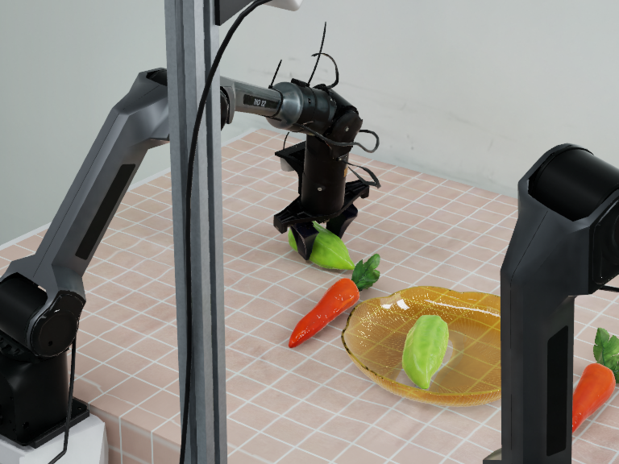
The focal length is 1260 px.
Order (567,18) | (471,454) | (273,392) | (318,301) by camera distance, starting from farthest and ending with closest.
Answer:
(567,18) > (318,301) > (273,392) > (471,454)

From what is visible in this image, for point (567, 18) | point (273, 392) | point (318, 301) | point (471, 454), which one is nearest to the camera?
point (471, 454)

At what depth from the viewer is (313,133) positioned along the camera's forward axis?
4.986 feet

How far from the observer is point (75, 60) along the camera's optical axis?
2423mm

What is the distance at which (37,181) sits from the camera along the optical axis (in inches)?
103.12

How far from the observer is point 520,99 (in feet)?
6.178

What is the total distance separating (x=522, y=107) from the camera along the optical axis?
1.885 m

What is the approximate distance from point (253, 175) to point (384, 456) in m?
0.779

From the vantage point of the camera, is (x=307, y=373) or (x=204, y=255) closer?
(x=204, y=255)

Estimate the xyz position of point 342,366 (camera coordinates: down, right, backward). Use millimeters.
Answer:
(160, 39, -1496)

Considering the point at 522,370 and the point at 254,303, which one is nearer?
the point at 522,370

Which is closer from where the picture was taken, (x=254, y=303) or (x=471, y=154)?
(x=254, y=303)

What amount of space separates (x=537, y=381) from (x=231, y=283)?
30.62 inches

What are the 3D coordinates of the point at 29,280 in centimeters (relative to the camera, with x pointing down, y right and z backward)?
(5.4, -30.8, -138.0)

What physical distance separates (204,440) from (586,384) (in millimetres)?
491

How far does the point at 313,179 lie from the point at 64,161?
3.439 feet

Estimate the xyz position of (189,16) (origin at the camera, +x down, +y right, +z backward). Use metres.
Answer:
(-0.164, -0.091, -0.954)

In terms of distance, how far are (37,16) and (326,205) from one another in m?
1.036

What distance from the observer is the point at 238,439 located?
1358 millimetres

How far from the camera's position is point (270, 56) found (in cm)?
213.7

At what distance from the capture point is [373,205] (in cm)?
191.8

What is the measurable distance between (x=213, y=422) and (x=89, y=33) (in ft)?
4.581

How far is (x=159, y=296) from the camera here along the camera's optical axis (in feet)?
5.413
